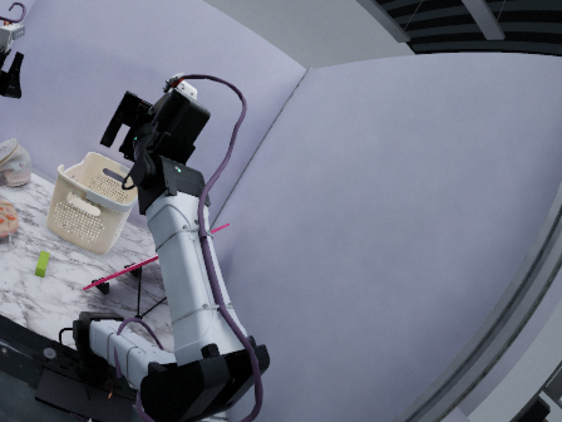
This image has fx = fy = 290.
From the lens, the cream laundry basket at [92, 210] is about 951 mm away.
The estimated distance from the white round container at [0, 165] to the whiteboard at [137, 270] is 607 mm.
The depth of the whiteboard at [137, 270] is 792 mm.
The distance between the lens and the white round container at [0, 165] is 613 mm.
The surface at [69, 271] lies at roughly 616 mm from the camera.
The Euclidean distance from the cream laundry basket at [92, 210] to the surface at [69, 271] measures 409 mm.
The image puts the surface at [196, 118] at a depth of 343 mm.
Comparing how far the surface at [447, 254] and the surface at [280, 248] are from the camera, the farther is the surface at [280, 248].
